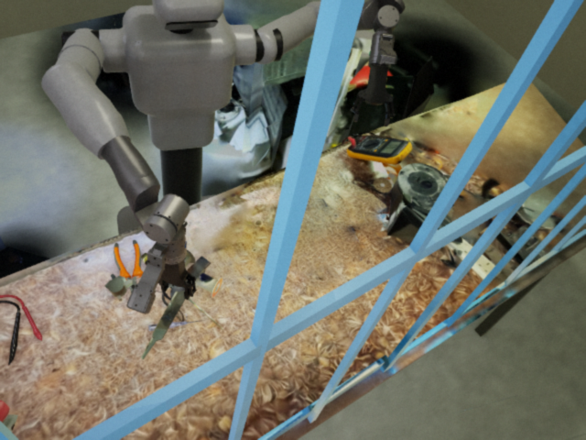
farther from camera: the grey flat file located at (178,301) than the yellow multimeter located at (378,144)? (Y/N) -> N
Is the distance from the camera to the blue metal grille located at (558,17) greater than the distance to pixel (233,59)? (Y/N) -> N
Answer this for the image: pixel (205,57) closer to the camera than pixel (178,185)? (Y/N) -> Y
Out of pixel (548,30) and pixel (228,71), which is closer in? -> Going with pixel (548,30).
Is pixel (146,63) nearer to the point the photo was taken from than pixel (538,172)? (Y/N) -> N
